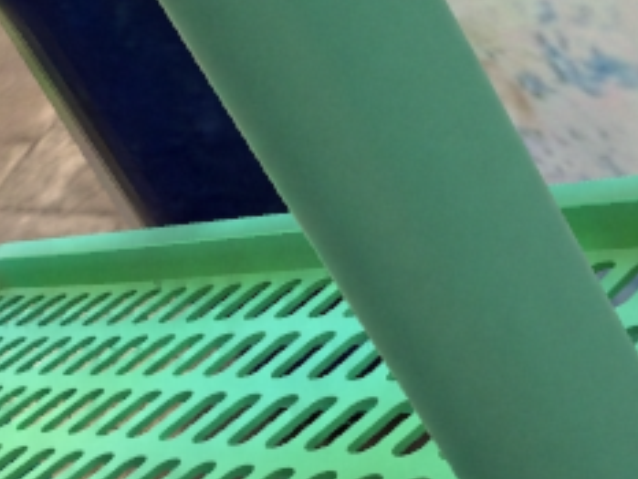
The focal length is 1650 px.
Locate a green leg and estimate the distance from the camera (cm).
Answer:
[606,452], 16.8 cm

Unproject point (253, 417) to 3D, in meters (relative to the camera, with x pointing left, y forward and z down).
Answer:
(0.019, 0.464, 0.050)

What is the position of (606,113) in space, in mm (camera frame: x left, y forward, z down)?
(-98, 572, -43)

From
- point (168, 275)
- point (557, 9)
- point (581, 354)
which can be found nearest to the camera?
point (581, 354)

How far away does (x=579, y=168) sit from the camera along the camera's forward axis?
59.0 centimetres

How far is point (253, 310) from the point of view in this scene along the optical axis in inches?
21.66

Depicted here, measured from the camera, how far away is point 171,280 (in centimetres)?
62.0

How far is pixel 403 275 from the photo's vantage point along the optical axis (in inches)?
6.24

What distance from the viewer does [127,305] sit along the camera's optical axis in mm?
615

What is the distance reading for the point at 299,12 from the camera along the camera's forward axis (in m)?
0.147

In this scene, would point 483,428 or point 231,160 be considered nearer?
point 483,428

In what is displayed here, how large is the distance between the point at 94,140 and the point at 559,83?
340 millimetres

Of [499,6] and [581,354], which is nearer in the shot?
[581,354]

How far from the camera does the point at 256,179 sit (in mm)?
834

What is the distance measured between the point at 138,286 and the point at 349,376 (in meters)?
0.185

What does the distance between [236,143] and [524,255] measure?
671 mm

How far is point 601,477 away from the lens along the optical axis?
0.553 ft

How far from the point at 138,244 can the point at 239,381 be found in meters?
0.146
